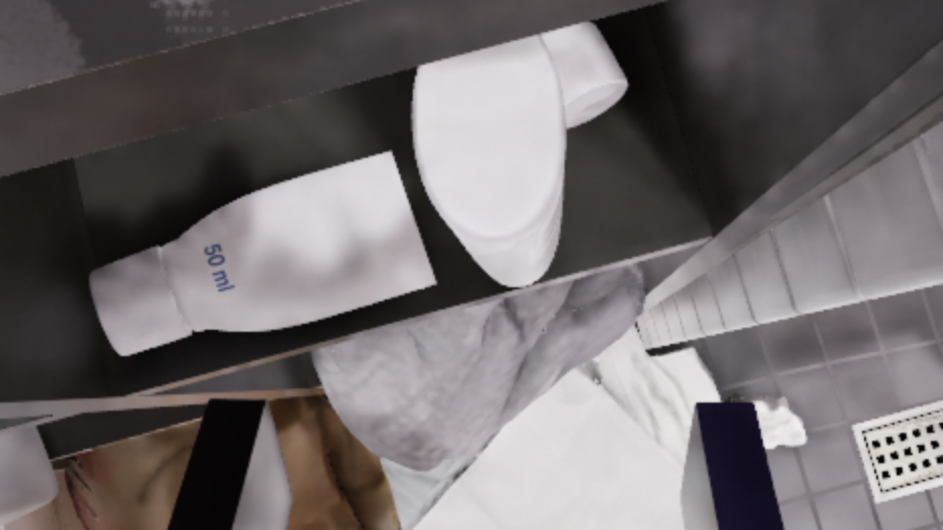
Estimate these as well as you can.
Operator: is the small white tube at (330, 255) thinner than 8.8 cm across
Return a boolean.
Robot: true
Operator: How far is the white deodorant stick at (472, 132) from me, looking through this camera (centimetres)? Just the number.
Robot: 20.2
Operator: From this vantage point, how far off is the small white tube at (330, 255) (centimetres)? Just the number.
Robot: 30.7
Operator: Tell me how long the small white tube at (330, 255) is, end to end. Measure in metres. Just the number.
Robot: 0.073
